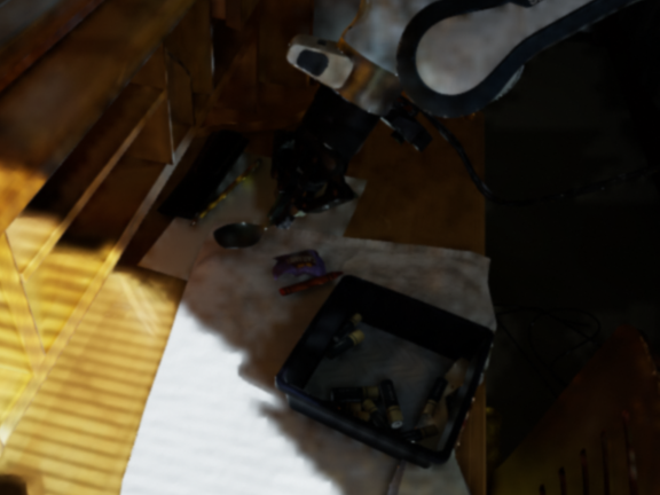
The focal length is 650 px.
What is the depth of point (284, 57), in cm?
105.9
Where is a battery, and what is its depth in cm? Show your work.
Position in the image: (345, 393)
Opposite edges: (331, 393), (379, 393)
Size in pixels = 379 − 331 = 48 px
Real size ≈ 4.8 cm
Depth = focal length × real size ÷ size in pixels = 650 × 4.8 ÷ 48 = 65.0 cm
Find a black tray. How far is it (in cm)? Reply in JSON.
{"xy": [402, 354], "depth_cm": 69.7}
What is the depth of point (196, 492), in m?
0.577
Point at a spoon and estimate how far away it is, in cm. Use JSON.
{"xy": [232, 234], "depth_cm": 77.3}
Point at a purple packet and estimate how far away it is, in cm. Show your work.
Position in the image: (311, 265)
Opposite edges: (275, 265), (324, 262)
Size in pixels = √((324 − 275)² + (265 − 262)²) = 49 px
Real size ≈ 6.2 cm
Depth = focal length × real size ÷ size in pixels = 650 × 6.2 ÷ 49 = 82.2 cm
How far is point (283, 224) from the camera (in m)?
0.784
